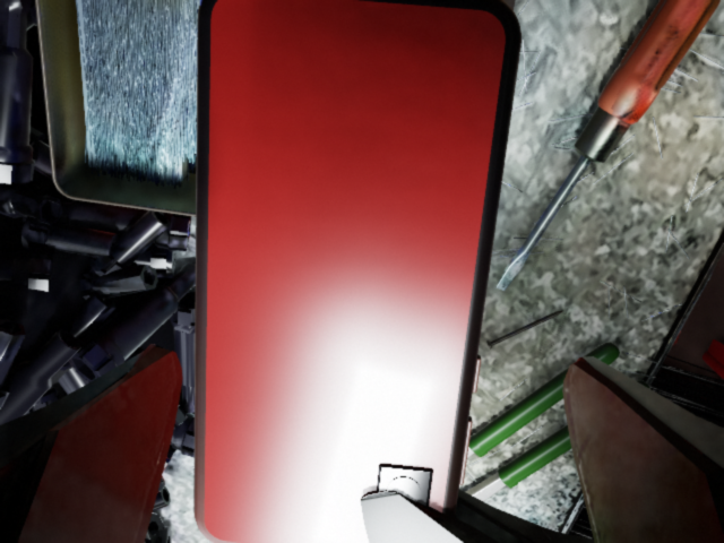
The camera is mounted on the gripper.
From the viewpoint, the green handled pliers @ column 519, row 413 is farther than point column 303, row 485 by approximately 0.170 m.
From the viewpoint, point column 656, row 346 is farther than point column 158, row 85 by approximately 0.069 m.
From the viewpoint, the red handled screwdriver @ column 644, row 71 is farther than point column 453, row 342 by approximately 0.091 m.
